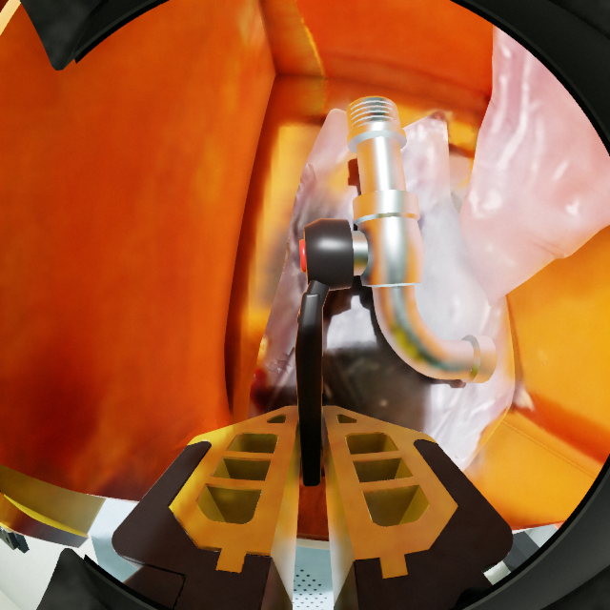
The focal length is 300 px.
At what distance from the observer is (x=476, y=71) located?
97 mm

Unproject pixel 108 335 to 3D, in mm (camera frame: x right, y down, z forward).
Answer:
(-42, 7, 54)

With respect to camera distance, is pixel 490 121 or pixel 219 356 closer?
pixel 490 121

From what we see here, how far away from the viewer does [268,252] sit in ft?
0.43

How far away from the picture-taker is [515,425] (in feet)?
0.35

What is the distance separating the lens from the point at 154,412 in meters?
0.07

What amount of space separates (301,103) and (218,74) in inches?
2.70

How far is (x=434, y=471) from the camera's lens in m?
0.05

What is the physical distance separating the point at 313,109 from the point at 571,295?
0.14 metres

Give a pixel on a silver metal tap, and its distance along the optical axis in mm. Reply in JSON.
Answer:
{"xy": [385, 233], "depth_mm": 71}

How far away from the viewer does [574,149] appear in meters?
0.05

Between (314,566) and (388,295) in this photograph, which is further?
(314,566)

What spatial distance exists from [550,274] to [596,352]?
0.04 meters

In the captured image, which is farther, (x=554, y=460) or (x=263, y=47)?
(x=263, y=47)

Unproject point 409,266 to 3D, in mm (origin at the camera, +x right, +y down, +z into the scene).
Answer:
(26, -10, 72)

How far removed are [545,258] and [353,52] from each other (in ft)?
0.41

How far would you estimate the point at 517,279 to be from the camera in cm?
9.3

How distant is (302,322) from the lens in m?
0.07
